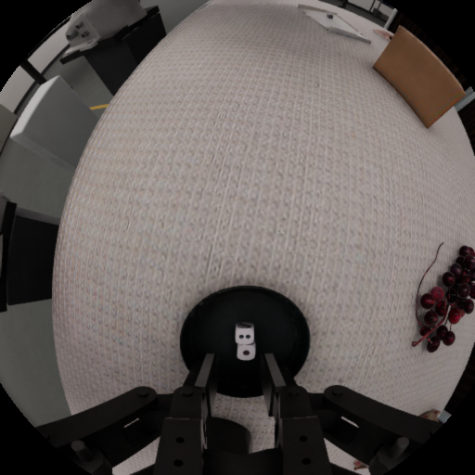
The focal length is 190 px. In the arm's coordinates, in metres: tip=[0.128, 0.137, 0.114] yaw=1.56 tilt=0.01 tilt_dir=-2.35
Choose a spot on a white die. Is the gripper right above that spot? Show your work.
White die: pixel (242, 328)
Spot straight below the gripper: (239, 356)
Gap right in the picture: about 0.002 m
Gap up in the picture: about 0.027 m
Picture right, in the arm's axes = (cos(yaw), sin(yaw)) = (cos(1.56), sin(1.56)) = (0.011, 1.000)
Picture up, in the arm's axes = (-sin(yaw), cos(yaw)) = (-1.000, 0.011)
Move = gap right * picture right + gap up * picture up = 0.002 * (0.011, 1.000) + 0.027 * (-1.000, 0.011) = (-0.027, 0.002) m
Target = tip + move = (0.128, 0.137) + (-0.027, 0.002) = (0.101, 0.139) m
Distance to move = sqrt((-0.027)^2 + 0.002^2) = 0.027 m
Lined up (within 0.02 m)? 0.027 >= 0.02, so no
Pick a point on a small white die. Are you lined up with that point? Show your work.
Small white die: pixel (242, 350)
Spot straight below the gripper: (239, 356)
Gap right in the picture: about 0.002 m
Gap up in the picture: about 0.012 m
Picture right, in the arm's axes = (cos(yaw), sin(yaw)) = (cos(1.56), sin(1.56)) = (0.011, 1.000)
Picture up, in the arm's axes = (-sin(yaw), cos(yaw)) = (-1.000, 0.011)
Move = gap right * picture right + gap up * picture up = 0.002 * (0.011, 1.000) + 0.012 * (-1.000, 0.011) = (-0.012, 0.002) m
Target = tip + move = (0.128, 0.137) + (-0.012, 0.002) = (0.116, 0.139) m
Distance to move = sqrt((-0.012)^2 + 0.002^2) = 0.012 m
Lined up (within 0.02 m)? 0.012 < 0.02, so yes
